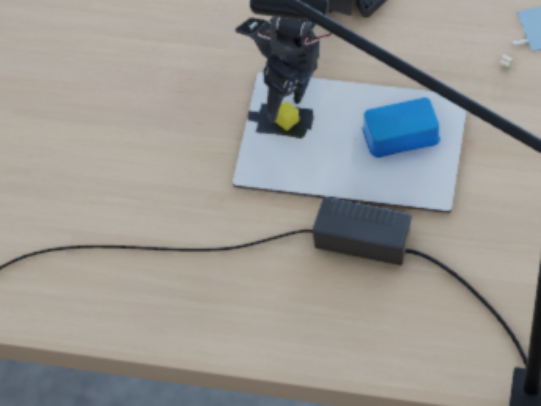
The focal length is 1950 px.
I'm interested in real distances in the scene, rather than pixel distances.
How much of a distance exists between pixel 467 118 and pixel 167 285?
49.1 cm

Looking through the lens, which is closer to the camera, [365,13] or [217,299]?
[217,299]

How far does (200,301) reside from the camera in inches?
100.86

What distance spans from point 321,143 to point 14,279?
462 millimetres

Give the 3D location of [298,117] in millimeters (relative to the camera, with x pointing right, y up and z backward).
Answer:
(38, 119, -2711)

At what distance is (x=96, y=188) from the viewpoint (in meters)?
2.676

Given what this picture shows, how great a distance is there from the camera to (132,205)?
265.6 centimetres

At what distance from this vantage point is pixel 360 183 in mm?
2655

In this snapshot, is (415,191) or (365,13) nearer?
(415,191)

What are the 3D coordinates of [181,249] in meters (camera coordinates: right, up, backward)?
(-0.119, -0.062, -2.606)

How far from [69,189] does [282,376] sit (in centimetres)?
42.1

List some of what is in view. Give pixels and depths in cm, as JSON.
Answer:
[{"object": "blue rectangular bin", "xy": [390, 131], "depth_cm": 265.9}, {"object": "dark grey ridged box", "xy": [357, 232], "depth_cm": 256.4}]

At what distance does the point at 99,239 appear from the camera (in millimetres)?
2625

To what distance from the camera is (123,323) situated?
8.355ft

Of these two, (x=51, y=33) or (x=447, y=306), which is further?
(x=51, y=33)

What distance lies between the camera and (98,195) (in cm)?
266.8

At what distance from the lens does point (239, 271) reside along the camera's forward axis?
2.587 meters

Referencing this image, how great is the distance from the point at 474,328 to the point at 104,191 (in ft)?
1.783
